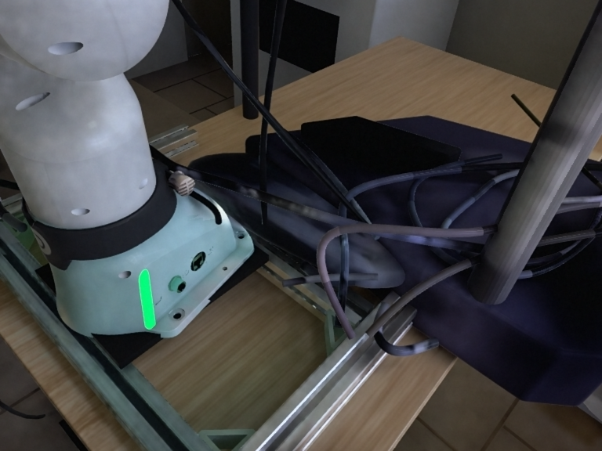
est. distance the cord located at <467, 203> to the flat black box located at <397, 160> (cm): 10.4
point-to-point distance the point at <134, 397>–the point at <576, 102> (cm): 44.6
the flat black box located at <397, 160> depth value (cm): 59.5
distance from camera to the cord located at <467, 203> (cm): 55.4
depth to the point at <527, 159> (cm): 36.0
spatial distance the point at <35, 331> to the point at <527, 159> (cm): 53.1
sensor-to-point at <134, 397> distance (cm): 44.0
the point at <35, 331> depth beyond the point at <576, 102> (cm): 20.7
